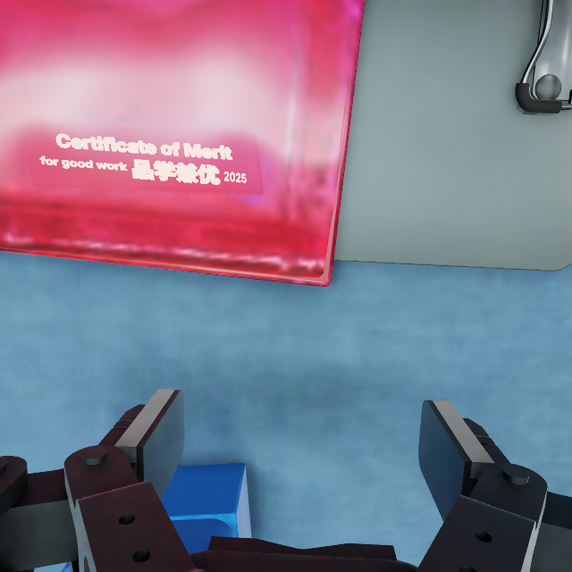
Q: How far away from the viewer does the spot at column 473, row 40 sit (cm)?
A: 18.6 centimeters
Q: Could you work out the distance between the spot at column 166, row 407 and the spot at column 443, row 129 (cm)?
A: 14.7 centimeters
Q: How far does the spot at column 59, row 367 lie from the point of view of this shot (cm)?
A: 21.5 centimeters
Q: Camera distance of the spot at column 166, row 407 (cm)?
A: 13.1 centimeters
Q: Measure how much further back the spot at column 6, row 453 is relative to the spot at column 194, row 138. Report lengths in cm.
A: 3.5 centimeters
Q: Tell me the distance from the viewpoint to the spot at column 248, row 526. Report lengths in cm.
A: 21.6 centimeters
